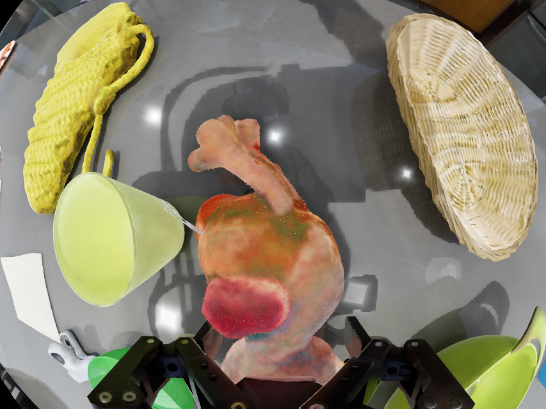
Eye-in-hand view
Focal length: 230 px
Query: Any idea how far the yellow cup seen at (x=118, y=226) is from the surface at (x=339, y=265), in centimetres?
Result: 17.5
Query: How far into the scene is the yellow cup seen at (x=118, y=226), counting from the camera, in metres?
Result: 0.166
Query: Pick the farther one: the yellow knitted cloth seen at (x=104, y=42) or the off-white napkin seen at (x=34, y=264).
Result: off-white napkin
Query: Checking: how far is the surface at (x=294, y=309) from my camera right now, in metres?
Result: 0.113
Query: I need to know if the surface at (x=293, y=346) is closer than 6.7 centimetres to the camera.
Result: no
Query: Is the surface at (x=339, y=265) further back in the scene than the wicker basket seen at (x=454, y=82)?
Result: no
